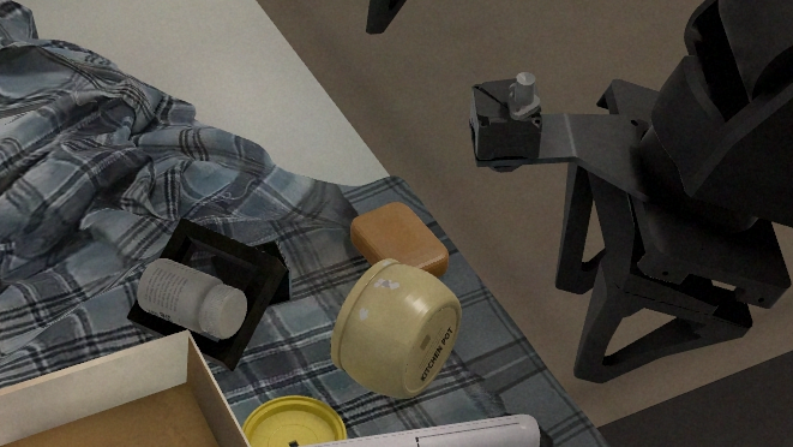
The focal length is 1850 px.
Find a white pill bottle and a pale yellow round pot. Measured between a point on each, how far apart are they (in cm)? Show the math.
White pill bottle: pixel (182, 299), depth ≈ 106.4 cm
Pale yellow round pot: pixel (389, 358), depth ≈ 103.3 cm
Difference across the image ≈ 12.3 cm
Depth difference = 106.4 − 103.3 = 3.1 cm
Total distance = √(difference across the image² + depth difference²) = √(12.3² + 3.1²) = 12.7 cm
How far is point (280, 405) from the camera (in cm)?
106.4
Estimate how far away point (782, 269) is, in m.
0.738
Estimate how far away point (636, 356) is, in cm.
77.8
